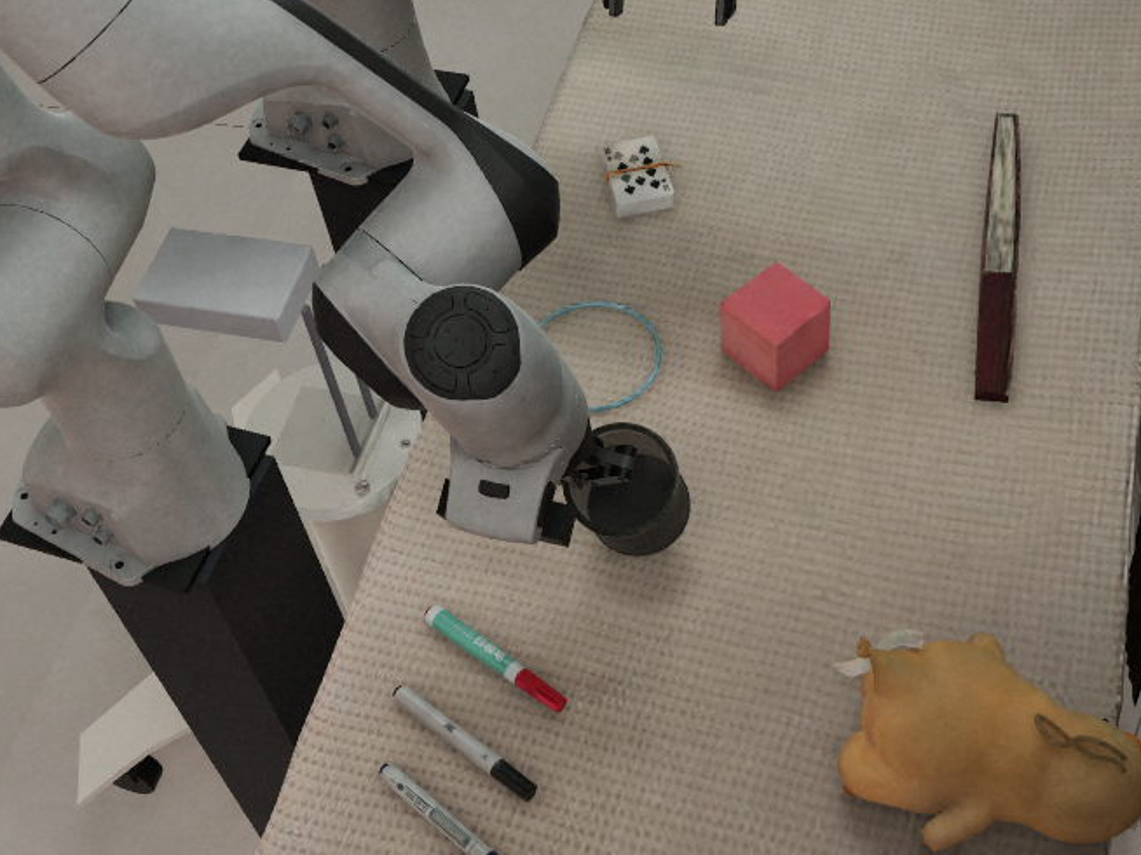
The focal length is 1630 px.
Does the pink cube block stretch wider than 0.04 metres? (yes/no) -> yes
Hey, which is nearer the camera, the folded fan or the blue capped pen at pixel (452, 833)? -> the blue capped pen
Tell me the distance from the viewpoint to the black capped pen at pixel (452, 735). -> roughly 1.28 metres
